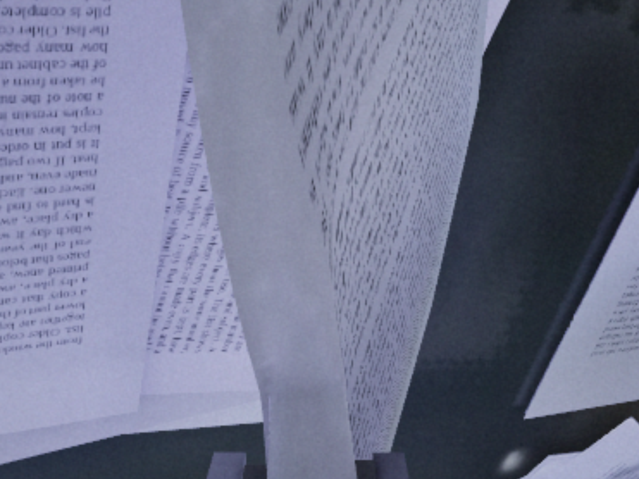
1. Find the depth of the point at (x=202, y=345).
350 millimeters.
2. Estimate, in the real 3D scene, the distance from the point at (x=241, y=235) to the white printed sheet at (x=221, y=419).
295 millimeters.
3. Say which is more distant from the camera: the point at (x=405, y=209) or the point at (x=305, y=464).
The point at (x=405, y=209).
4. distance camera the white printed sheet at (x=221, y=419)
383 millimeters.
5. What's the front-to-back distance from the point at (x=241, y=235) to the point at (x=83, y=207), relative to the camera?
194 millimeters.
6. Could you estimate how far the point at (x=104, y=81) is from the camera?
268 millimeters.
7. Estimate the distance from the camera to the point at (x=281, y=347).
105 millimeters.
